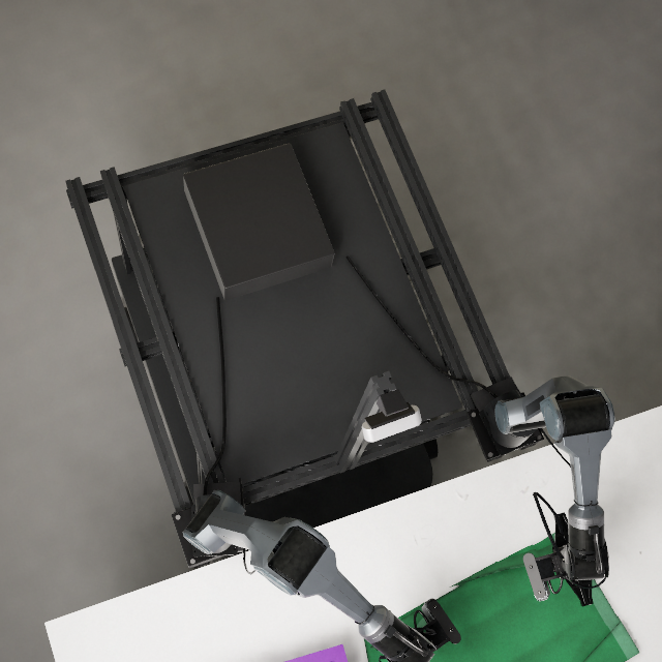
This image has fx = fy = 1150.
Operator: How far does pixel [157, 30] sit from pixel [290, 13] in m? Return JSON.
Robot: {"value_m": 0.39}
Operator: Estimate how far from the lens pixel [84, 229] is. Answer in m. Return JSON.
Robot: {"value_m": 2.28}
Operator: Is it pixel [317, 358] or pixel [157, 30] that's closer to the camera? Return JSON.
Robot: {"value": "pixel [317, 358]"}
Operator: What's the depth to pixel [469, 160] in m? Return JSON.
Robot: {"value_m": 3.25}
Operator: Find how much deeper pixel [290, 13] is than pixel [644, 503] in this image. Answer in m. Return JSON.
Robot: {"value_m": 1.16}
